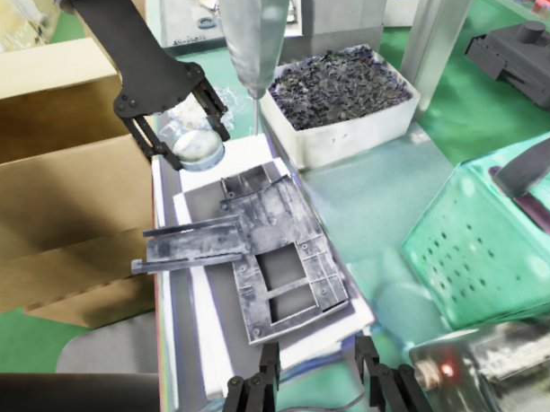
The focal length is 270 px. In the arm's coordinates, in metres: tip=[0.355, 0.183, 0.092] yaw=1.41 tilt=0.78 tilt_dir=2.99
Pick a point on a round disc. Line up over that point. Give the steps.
Round disc: at (198, 143)
Going straight down, the gripper lands at: (315, 358)
Offset right in the picture ~ -0.108 m
Offset up in the picture ~ 0.204 m
Picture right, in the arm's axes = (cos(yaw), sin(yaw)) = (cos(1.41), sin(1.41)) = (0.160, 0.987)
Picture up, in the arm's axes = (-sin(yaw), cos(yaw)) = (-0.987, 0.160)
Move = offset right * picture right + offset up * picture up = -0.108 * (0.160, 0.987) + 0.204 * (-0.987, 0.160) = (-0.219, -0.074) m
Target = tip + move = (0.355, 0.183) + (-0.219, -0.074) = (0.136, 0.109) m
Length of the move = sqrt((-0.219)**2 + (-0.074)**2) = 0.231 m
Lined up before moving (within 0.02 m)? 0.231 >= 0.02, so no
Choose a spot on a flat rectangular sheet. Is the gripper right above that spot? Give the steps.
Flat rectangular sheet: at (185, 388)
Going straight down, the gripper lands at: (315, 358)
Offset right in the picture ~ -0.118 m
Offset up in the picture ~ -0.016 m
Picture right, in the arm's axes = (cos(yaw), sin(yaw)) = (cos(1.41), sin(1.41)) = (0.160, 0.987)
Picture up, in the arm's axes = (-sin(yaw), cos(yaw)) = (-0.987, 0.160)
Move = offset right * picture right + offset up * picture up = -0.118 * (0.160, 0.987) + (-0.016) * (-0.987, 0.160) = (-0.003, -0.119) m
Target = tip + move = (0.355, 0.183) + (-0.003, -0.119) = (0.352, 0.064) m
Length of the move = sqrt((-0.003)**2 + (-0.119)**2) = 0.119 m
Lined up (within 0.02 m)? 0.119 >= 0.02, so no
